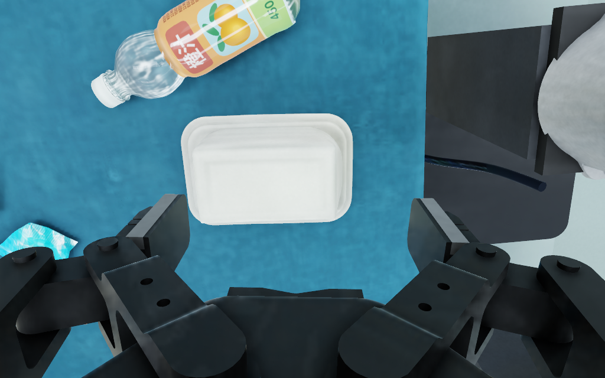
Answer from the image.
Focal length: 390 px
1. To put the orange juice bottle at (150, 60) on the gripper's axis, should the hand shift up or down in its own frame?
up
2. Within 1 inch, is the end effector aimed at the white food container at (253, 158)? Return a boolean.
false
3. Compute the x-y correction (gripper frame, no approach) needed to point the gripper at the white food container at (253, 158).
left by 1.9 inches, down by 1.7 inches
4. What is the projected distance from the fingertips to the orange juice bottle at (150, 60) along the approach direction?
8.4 inches
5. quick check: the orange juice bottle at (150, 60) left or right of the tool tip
left
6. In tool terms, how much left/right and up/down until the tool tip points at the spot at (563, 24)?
right by 10.0 inches, up by 3.1 inches
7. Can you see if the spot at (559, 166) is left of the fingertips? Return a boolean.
false
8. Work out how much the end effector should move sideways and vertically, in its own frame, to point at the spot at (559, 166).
right by 11.0 inches, down by 2.5 inches
